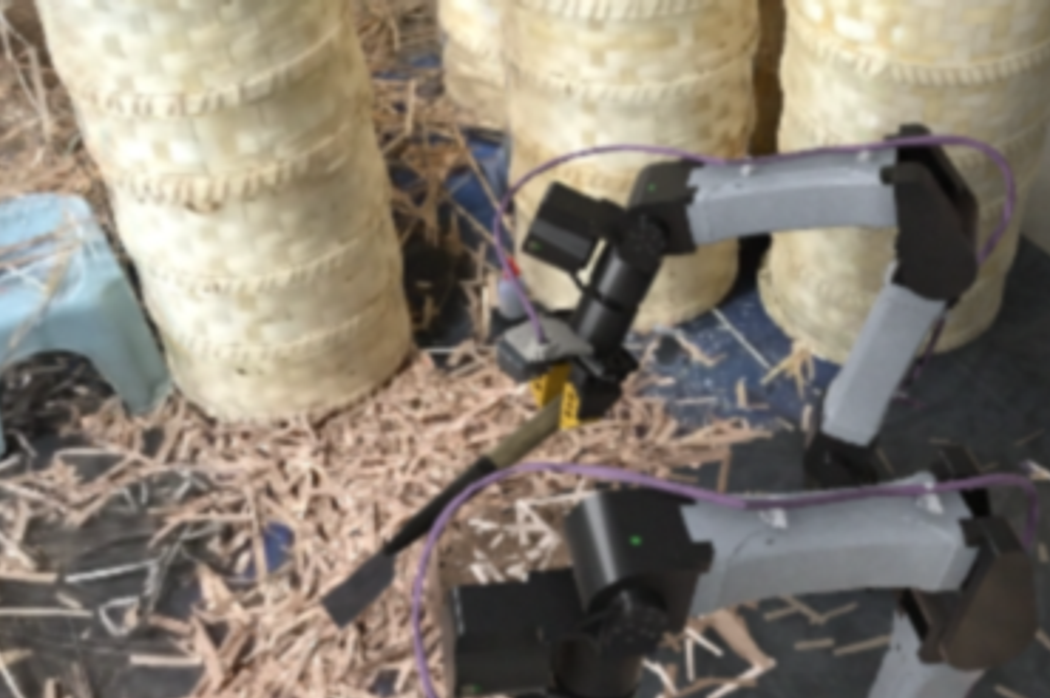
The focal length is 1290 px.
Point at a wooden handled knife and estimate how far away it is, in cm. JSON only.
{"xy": [537, 429], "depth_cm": 128.6}
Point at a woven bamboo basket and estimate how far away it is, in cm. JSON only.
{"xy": [313, 273], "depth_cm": 134.9}
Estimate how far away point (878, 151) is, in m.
1.091
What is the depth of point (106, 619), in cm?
130.1
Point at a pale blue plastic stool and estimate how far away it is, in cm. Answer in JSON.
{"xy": [120, 333], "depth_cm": 141.7}
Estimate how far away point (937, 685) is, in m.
0.889
